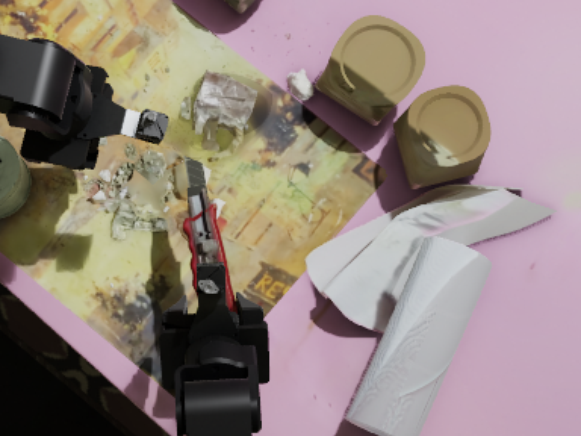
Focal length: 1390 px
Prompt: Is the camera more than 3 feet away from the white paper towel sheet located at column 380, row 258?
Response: yes

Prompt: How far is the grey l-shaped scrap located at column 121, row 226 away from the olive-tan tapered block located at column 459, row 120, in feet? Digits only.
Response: 1.2

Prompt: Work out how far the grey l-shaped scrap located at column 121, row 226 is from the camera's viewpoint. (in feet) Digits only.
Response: 4.9

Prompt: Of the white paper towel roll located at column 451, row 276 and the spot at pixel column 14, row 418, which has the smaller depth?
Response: white paper towel roll located at column 451, row 276

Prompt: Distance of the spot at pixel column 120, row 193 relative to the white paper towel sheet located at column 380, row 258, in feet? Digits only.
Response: 0.9

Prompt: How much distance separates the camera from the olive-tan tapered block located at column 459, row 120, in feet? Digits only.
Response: 4.7

